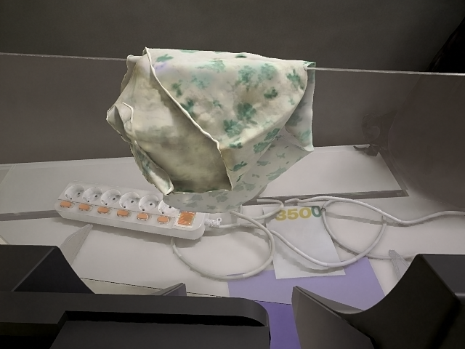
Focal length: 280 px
How far ahead, along the approach direction, is the green patterned cloth at (176,134) from the gripper fingers?
Answer:
About 8.4 cm.
Move the end effector until it points at the green patterned cloth at (176,134) — how far in each direction, sideways and vertical?
Answer:
4.8 cm to the left and 6.0 cm up, roughly.
How far must the jaws travel forward to reach the level of the spot at pixel (127,91)?
Answer:
Approx. 10.0 cm.
From the jaws, how far left or right is the spot at pixel (235,99)?
Answer:
Looks like 0.5 cm to the left.
